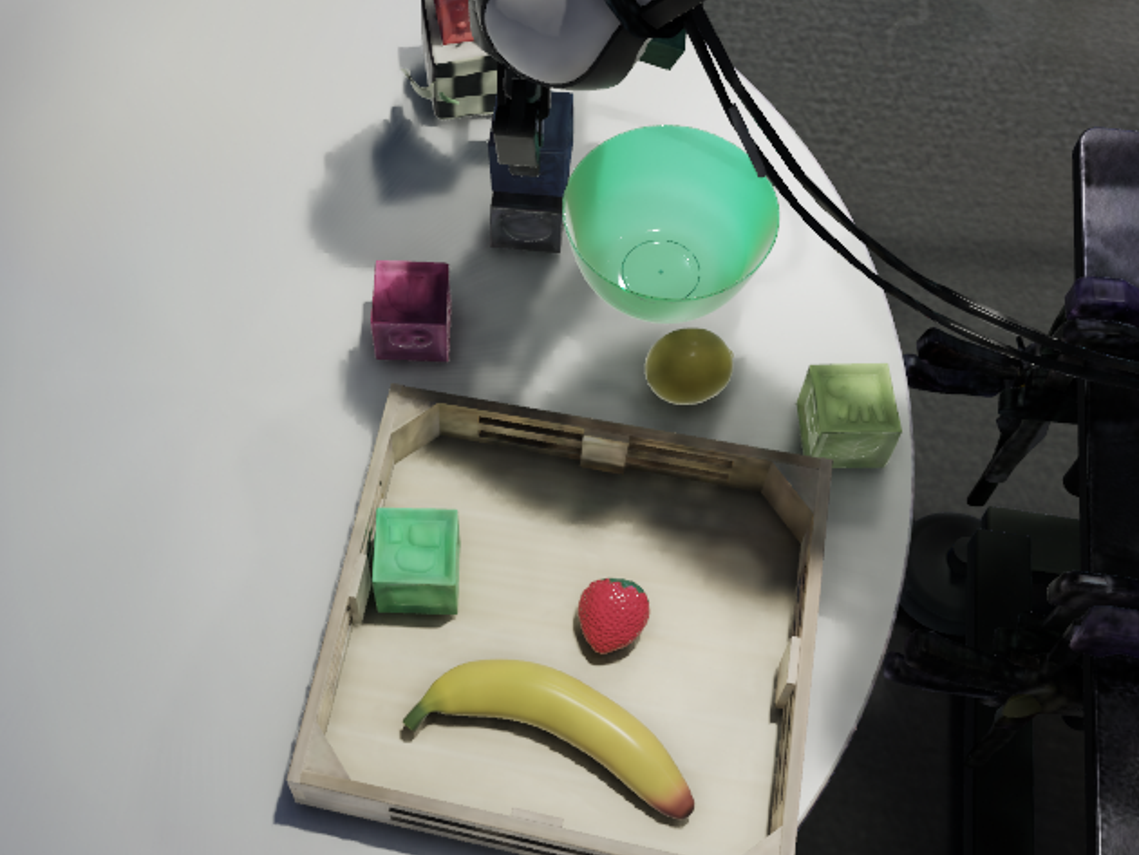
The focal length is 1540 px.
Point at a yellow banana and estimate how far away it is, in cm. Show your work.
Position in the image: (574, 711)
Edges: (434, 682), (675, 764)
Span in pixels = sqrt((675 - 434)**2 + (764 - 682)**2) = 255 px
True span ~ 15.6 cm
Depth = focal length * true span / span in pixels = 1540 * 15.6 / 255 = 94.2 cm
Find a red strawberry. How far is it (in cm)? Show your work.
Position in the image: (604, 629)
Edges: (580, 623), (648, 600)
Span in pixels = sqrt((648 - 580)**2 + (623 - 600)**2) = 72 px
True span ~ 4.7 cm
Depth = focal length * true span / span in pixels = 1540 * 4.7 / 72 = 100.5 cm
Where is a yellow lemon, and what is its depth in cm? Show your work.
Position in the image: (682, 357)
Edges: (645, 366), (732, 366)
Span in pixels = 732 - 645 = 87 px
True span ~ 5.9 cm
Depth = focal length * true span / span in pixels = 1540 * 5.9 / 87 = 104.4 cm
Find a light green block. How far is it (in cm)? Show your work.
Position in the image: (856, 409)
Edges: (848, 363), (848, 468)
Span in pixels = 468 - 363 = 105 px
True span ~ 7.4 cm
Depth = focal length * true span / span in pixels = 1540 * 7.4 / 105 = 108.5 cm
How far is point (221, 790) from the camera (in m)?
0.985
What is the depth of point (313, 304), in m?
1.172
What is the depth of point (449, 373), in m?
1.132
